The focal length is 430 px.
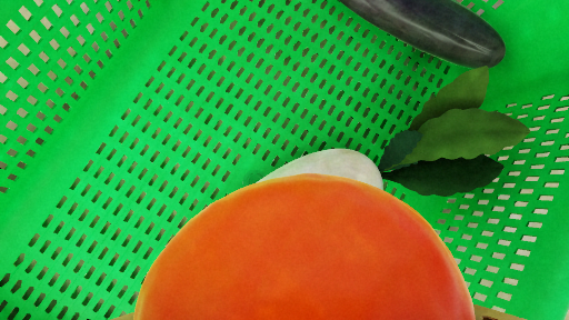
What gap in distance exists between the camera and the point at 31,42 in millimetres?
180

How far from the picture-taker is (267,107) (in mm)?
264

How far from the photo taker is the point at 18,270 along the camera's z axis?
0.735ft

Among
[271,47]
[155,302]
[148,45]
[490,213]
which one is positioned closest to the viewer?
[155,302]

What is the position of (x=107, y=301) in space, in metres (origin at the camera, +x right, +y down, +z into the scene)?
(-0.094, 0.075, 0.230)

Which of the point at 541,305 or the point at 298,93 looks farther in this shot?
the point at 298,93

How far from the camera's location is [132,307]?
0.760 feet

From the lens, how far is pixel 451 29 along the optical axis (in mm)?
258

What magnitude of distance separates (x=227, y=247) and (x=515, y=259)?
0.583 feet

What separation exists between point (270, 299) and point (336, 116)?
0.222 metres

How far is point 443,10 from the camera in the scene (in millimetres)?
258

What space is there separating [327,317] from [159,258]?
0.104 feet

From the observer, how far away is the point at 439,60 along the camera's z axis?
0.299m

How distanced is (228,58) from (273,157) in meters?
0.067

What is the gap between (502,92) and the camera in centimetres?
27.7

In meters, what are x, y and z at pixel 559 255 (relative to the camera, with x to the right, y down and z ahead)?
(0.115, 0.040, 0.181)
